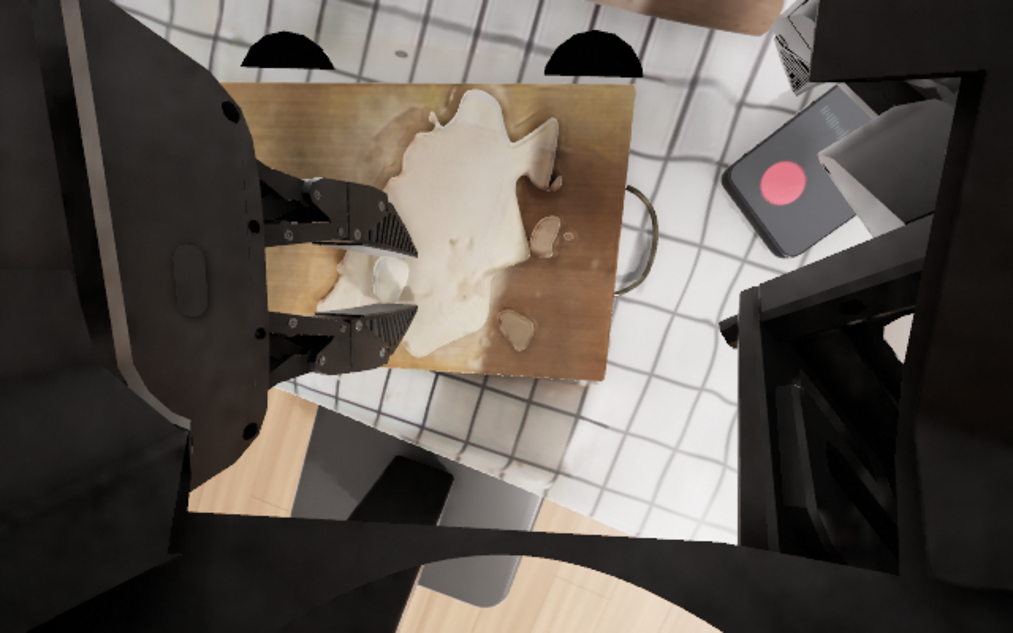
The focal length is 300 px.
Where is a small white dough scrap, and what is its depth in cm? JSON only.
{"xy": [390, 271], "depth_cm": 19.8}
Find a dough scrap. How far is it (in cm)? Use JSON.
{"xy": [515, 329], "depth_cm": 20.9}
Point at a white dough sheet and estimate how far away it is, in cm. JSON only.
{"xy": [462, 197], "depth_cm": 19.9}
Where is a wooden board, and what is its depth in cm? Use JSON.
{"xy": [564, 325], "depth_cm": 20.9}
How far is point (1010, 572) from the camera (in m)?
0.009
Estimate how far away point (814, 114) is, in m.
0.186
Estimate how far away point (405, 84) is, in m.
0.200
